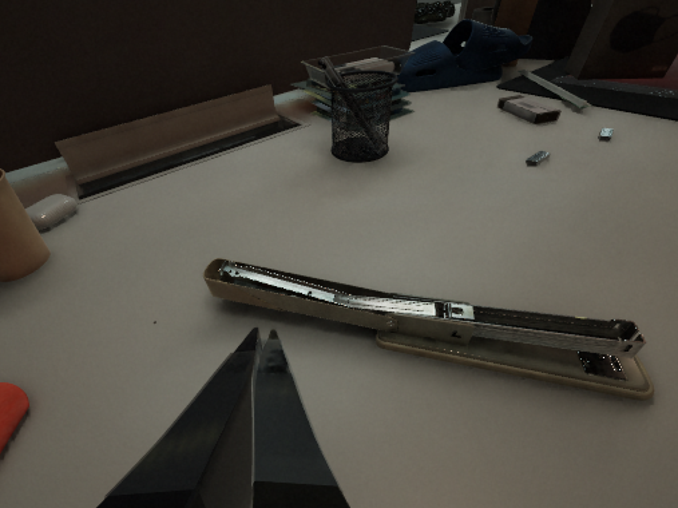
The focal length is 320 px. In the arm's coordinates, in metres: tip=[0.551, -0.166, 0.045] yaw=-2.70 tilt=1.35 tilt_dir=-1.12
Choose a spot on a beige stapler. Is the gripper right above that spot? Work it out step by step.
Beige stapler: pixel (562, 354)
Spot straight below the gripper: (298, 462)
Gap right in the image ≈ 0.171 m
Gap up in the image ≈ 0.054 m
Image right, in the arm's axes = (cos(yaw), sin(yaw)) = (cos(-2.70), sin(-2.70)) = (-0.904, -0.427)
Image up, in the arm's axes = (-sin(yaw), cos(yaw)) = (0.427, -0.904)
Move = gap right × image right + gap up × image up = 0.171 × (-0.904, -0.427) + 0.054 × (0.427, -0.904) = (-0.132, -0.122) m
New position = tip + move = (0.551, -0.166) + (-0.132, -0.122) = (0.419, -0.288) m
Distance to move = √((-0.132)² + (-0.122)²) = 0.180 m
Lined up (within 0.02 m)? 0.180 ≥ 0.02, so no
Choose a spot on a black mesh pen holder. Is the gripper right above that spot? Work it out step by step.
Black mesh pen holder: pixel (355, 155)
Spot straight below the gripper: (298, 462)
Gap right in the image ≈ 0.075 m
Gap up in the image ≈ 0.360 m
Image right, in the arm's axes = (cos(yaw), sin(yaw)) = (cos(-2.70), sin(-2.70)) = (-0.904, -0.427)
Image up, in the arm's axes = (-sin(yaw), cos(yaw)) = (0.427, -0.904)
Move = gap right × image right + gap up × image up = 0.075 × (-0.904, -0.427) + 0.360 × (0.427, -0.904) = (0.086, -0.357) m
New position = tip + move = (0.551, -0.166) + (0.086, -0.357) = (0.637, -0.523) m
Distance to move = √(0.086² + (-0.357)²) = 0.367 m
Lined up (within 0.02 m)? 0.367 ≥ 0.02, so no
